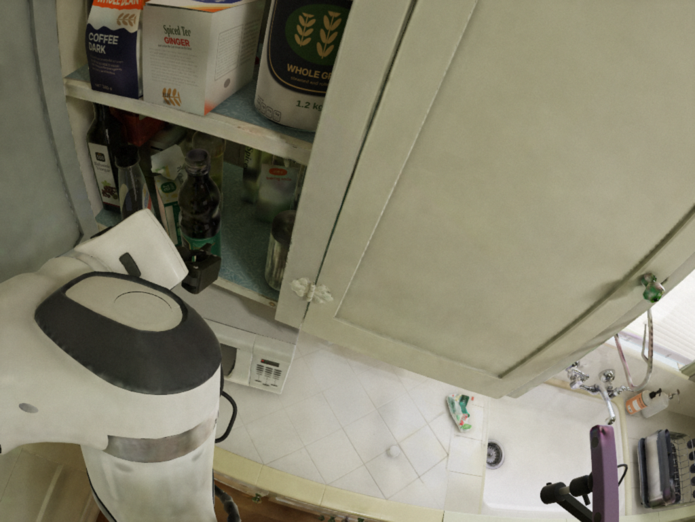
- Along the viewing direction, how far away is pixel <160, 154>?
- 52.9 centimeters
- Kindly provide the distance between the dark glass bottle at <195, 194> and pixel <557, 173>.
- 42.6 centimeters
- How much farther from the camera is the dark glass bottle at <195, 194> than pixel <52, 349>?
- 30.8 centimeters
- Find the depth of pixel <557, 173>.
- 28.7 centimeters
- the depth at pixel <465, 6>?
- 20.9 centimeters
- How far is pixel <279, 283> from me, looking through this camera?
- 58.1 centimeters
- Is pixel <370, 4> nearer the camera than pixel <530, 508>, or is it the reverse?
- pixel <370, 4>
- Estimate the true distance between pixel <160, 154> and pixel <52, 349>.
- 49.4 centimeters
